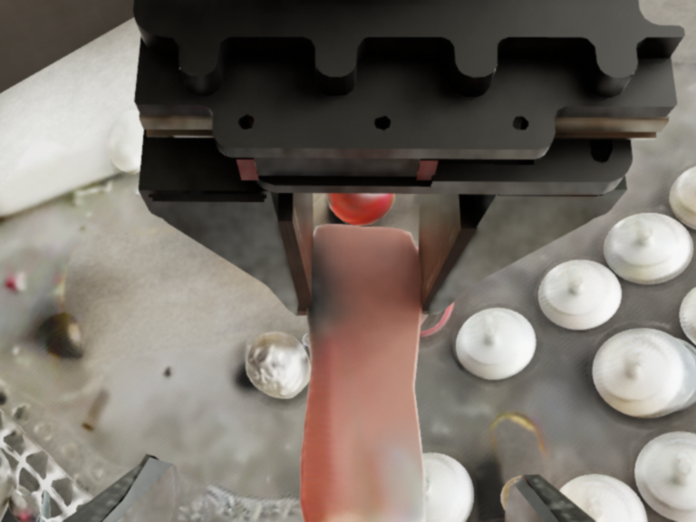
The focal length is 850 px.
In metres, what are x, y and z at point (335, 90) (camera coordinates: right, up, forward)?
(-0.002, 0.025, 0.124)

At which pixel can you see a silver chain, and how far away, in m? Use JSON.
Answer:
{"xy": [53, 475], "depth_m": 0.317}

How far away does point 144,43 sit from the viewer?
0.421 ft

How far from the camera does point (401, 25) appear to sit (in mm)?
123

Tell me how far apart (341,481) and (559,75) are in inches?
3.89

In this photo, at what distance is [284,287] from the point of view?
190 mm

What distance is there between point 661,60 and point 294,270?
82 mm

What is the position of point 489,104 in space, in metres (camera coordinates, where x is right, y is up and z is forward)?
(0.021, 0.023, 0.125)

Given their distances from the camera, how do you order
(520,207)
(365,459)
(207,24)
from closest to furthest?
(207,24) < (520,207) < (365,459)

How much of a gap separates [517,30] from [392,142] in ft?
0.079

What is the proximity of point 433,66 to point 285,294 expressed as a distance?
8.2cm

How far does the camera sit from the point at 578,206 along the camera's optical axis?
146 mm

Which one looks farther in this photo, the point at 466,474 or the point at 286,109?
the point at 466,474

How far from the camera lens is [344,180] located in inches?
5.34

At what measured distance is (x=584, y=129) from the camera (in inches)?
5.17

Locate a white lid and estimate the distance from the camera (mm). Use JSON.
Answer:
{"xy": [642, 260], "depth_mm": 303}

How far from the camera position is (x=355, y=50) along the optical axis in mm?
122

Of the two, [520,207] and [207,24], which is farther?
[520,207]

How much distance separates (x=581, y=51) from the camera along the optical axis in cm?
12.6
